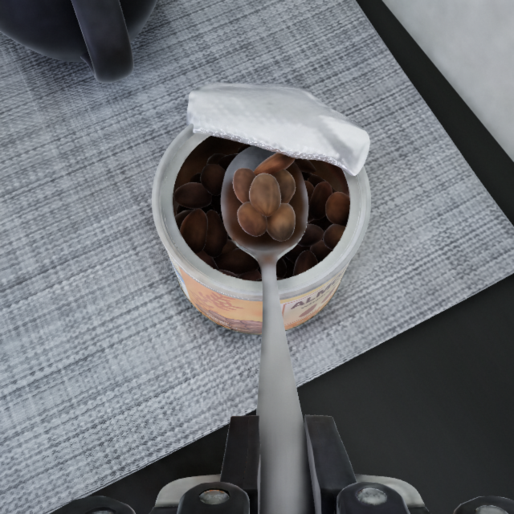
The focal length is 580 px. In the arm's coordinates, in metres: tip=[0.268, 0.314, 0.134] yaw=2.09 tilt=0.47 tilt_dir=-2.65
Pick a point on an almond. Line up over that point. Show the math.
Almond: pixel (284, 215)
Where the gripper would land: (267, 462)
Offset right in the picture ≈ 0.005 m
Offset up in the picture ≈ 0.088 m
Picture right, in the arm's axes = (cos(yaw), sin(yaw)) = (cos(2.09), sin(2.09)) = (-0.496, 0.868)
Picture up, in the arm's axes = (-sin(yaw), cos(yaw)) = (-0.868, -0.496)
Move = offset right * picture right + offset up * picture up = 0.005 * (-0.496, 0.868) + 0.088 * (-0.868, -0.496) = (-0.079, -0.039) m
New position = tip + move = (0.268, 0.314) + (-0.079, -0.039) = (0.189, 0.275) m
Length of the move = sqrt((-0.079)^2 + (-0.039)^2) = 0.088 m
Lined up already (within 0.02 m)? 0.088 >= 0.02, so no
